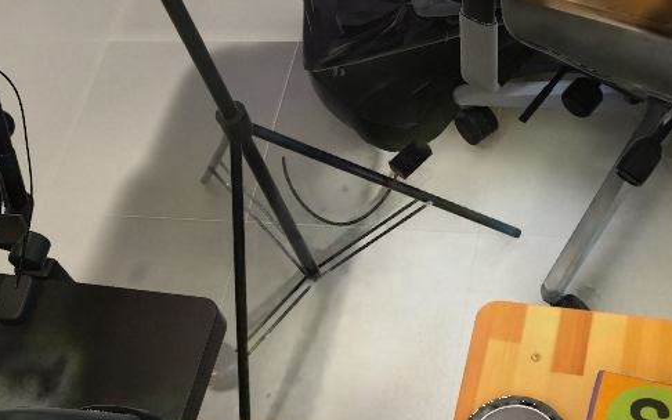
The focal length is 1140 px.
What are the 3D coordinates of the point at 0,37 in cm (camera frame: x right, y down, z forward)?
(-68.5, -35.2, 234.1)

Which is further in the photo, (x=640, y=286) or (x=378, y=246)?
(x=378, y=246)

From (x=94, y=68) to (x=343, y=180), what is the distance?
0.61 meters

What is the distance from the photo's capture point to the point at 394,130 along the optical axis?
187.9 centimetres

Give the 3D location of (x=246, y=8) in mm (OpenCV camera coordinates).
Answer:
(-172, -389, 2210)

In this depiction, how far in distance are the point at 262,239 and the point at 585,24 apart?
0.76m

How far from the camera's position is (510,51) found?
4.791 ft

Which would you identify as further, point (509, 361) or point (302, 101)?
point (302, 101)

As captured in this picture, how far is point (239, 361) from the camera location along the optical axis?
159.3cm

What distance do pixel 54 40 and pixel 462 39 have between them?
1207 millimetres

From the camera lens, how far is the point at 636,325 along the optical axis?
1.02 m

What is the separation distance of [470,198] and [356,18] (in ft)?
1.30

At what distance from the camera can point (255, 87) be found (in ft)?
6.86

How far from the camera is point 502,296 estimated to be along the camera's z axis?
1728 mm

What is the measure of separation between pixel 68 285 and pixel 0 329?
0.07m

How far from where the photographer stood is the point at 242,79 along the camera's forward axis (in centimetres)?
211.0

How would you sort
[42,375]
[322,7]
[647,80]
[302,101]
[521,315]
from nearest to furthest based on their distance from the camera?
1. [42,375]
2. [521,315]
3. [647,80]
4. [322,7]
5. [302,101]

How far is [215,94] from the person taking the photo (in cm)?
140.5

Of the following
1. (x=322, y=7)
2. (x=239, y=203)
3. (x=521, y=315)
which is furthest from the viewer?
(x=322, y=7)

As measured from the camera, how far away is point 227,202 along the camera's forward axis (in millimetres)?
1959

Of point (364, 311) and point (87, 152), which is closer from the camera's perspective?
point (364, 311)

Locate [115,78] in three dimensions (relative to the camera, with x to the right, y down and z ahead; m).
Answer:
(-0.423, -0.253, 2.194)

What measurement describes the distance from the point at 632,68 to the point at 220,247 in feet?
2.76
